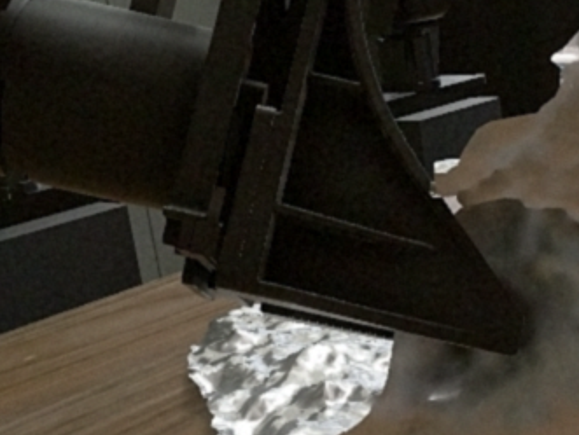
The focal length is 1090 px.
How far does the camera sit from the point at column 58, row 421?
44.3 cm
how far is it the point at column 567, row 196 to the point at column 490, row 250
4.9 cm
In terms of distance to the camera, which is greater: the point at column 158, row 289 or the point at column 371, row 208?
the point at column 158, row 289
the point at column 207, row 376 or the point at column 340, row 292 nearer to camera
the point at column 340, row 292
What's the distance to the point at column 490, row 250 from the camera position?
32.7 cm
